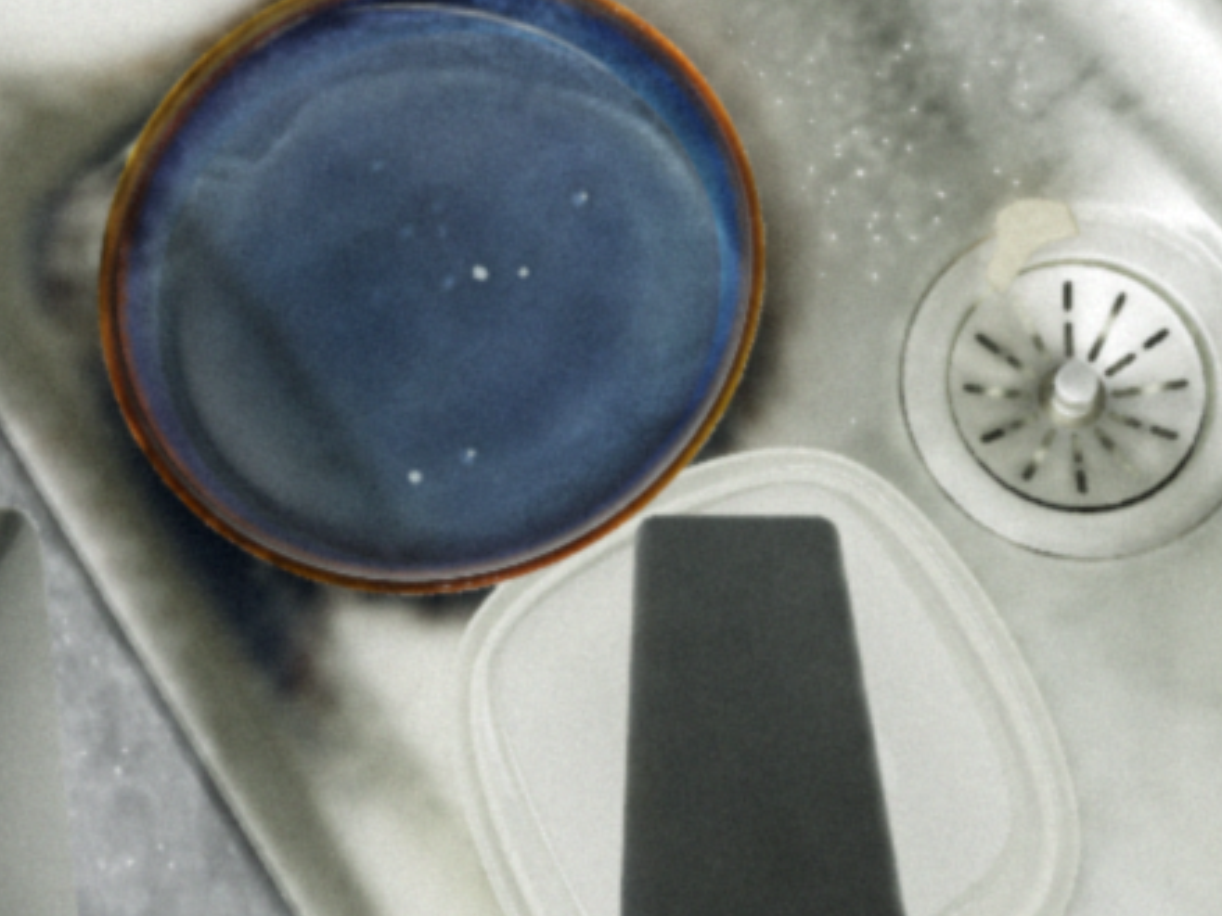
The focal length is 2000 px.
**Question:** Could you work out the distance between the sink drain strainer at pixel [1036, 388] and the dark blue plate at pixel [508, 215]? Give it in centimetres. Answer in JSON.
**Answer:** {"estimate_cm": 18.6}

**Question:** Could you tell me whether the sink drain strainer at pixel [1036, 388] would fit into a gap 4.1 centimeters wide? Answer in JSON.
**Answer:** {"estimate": false}

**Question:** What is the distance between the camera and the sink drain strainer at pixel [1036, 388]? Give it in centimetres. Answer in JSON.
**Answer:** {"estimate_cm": 67.0}

